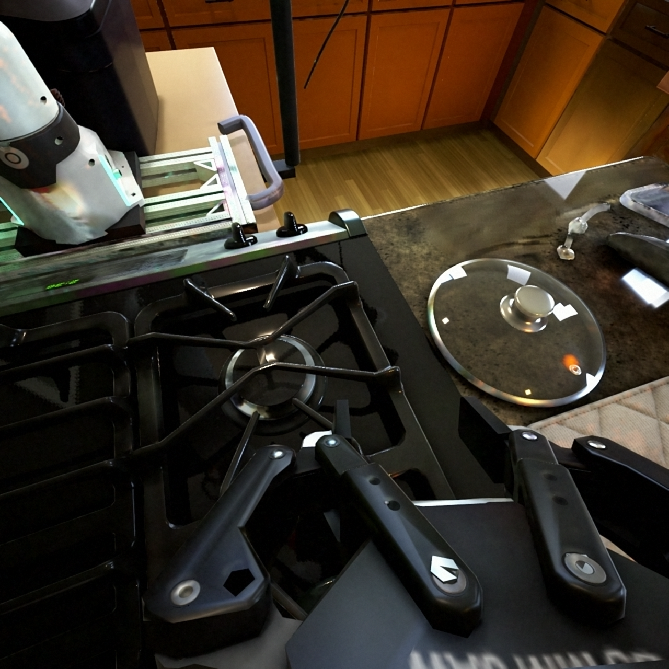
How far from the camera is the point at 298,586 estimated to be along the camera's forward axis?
0.788ft

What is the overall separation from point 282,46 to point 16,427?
60.8 cm

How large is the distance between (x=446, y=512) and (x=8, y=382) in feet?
1.365

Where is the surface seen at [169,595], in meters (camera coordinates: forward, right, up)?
(0.061, -0.031, -0.049)

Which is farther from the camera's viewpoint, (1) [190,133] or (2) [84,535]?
(1) [190,133]

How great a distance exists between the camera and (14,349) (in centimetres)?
30.3

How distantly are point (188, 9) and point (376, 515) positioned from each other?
75.73 inches

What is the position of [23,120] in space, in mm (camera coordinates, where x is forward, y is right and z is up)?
(365, -351, 241)

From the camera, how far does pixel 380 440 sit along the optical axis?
11.72 inches

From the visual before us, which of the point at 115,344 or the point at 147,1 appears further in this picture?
the point at 147,1

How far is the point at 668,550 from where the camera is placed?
0.087m

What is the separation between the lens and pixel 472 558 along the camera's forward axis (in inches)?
2.75

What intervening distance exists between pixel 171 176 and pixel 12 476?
55.5 cm

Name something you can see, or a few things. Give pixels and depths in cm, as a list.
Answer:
- glass pan lid (511,309): 33.9 cm
- stove knob (236,244): 42.9 cm

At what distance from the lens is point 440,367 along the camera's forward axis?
1.112 feet

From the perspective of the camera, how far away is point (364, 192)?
1938 millimetres

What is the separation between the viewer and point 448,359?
0.333 metres
